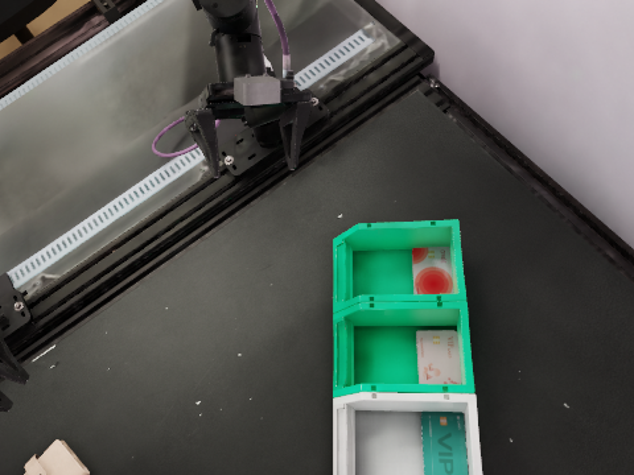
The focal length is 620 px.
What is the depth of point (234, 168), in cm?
107.2
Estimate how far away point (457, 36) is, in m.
0.998
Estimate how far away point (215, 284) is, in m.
1.006
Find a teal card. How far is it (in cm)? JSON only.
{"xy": [436, 433], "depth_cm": 82.8}
